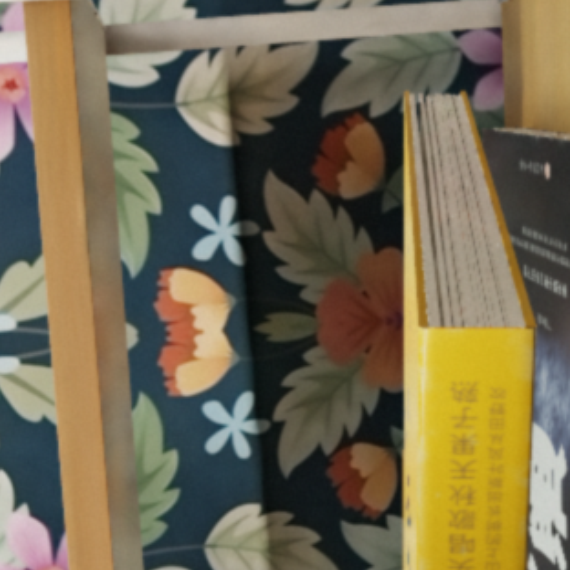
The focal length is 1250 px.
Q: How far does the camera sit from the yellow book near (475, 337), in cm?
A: Approximately 12.7 cm.
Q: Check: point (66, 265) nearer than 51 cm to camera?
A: Yes.
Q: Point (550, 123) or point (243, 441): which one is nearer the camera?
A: It looks like point (550, 123) is nearer.
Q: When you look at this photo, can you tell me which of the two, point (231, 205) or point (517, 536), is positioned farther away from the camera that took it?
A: Point (231, 205) is the more distant one.
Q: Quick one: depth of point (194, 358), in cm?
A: I'd say 60.8 cm.
